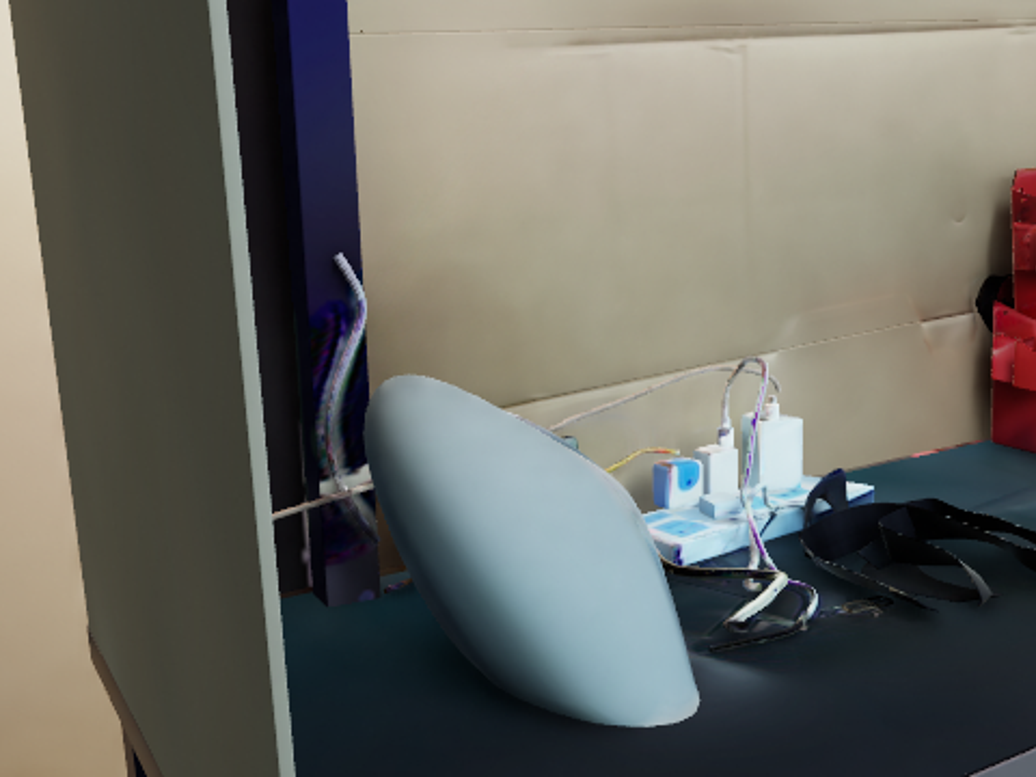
[request] will need to grip the smooth gray curved shell, how wide is it
[reply] Somewhere near 0.148 m.
[request] How long is the smooth gray curved shell, as best you can tell?
[reply] About 0.239 m, I think.
